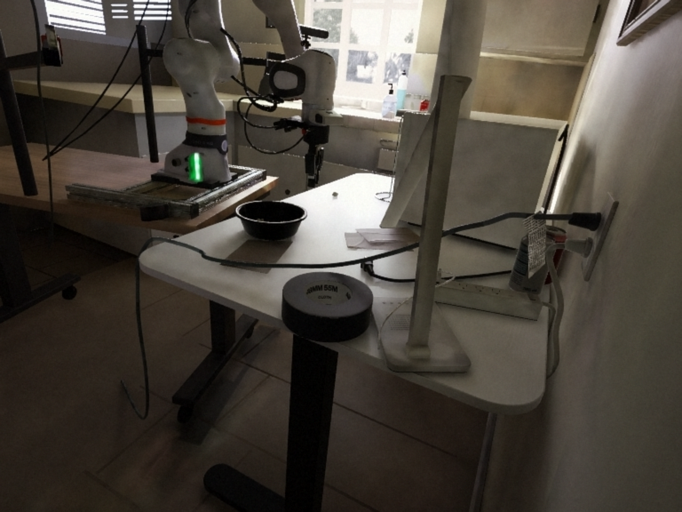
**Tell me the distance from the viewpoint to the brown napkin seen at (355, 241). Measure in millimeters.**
995 mm

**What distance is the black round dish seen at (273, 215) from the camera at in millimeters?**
1069 mm

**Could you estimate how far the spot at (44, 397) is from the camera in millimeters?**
1394 mm

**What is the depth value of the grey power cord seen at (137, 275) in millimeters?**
892 mm

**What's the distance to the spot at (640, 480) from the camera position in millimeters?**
240 mm

